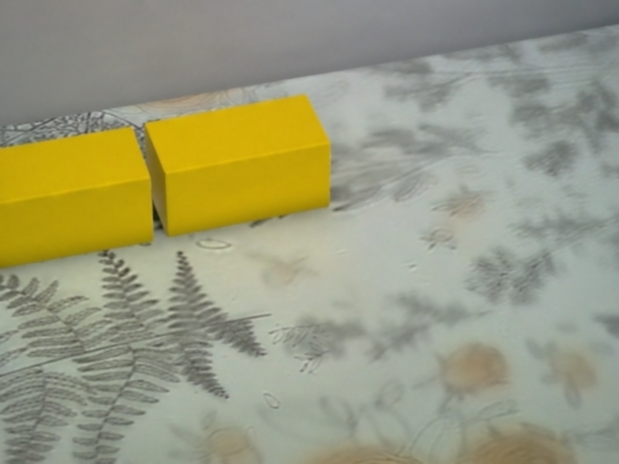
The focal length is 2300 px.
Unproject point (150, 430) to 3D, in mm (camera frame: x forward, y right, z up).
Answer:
(614, -42, -53)

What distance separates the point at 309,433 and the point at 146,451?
0.144ft

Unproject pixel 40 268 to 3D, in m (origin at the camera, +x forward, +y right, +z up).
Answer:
(0.663, -0.078, -0.010)

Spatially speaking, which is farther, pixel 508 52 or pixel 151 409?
pixel 508 52

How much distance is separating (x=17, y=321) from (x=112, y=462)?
62 millimetres

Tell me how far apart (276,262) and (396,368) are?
55mm

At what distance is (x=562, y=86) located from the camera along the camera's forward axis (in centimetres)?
73.1

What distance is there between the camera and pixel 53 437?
0.612 meters

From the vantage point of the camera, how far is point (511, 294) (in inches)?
25.84

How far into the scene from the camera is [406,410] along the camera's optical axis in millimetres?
621

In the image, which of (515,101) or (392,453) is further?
(515,101)

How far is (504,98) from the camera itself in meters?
0.726

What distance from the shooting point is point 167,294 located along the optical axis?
2.150ft

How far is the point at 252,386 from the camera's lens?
0.627 m

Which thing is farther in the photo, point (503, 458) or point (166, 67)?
point (166, 67)

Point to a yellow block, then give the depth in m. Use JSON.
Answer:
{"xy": [268, 137], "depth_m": 0.670}

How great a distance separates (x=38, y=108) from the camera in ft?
2.381

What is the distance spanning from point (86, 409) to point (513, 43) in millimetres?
210
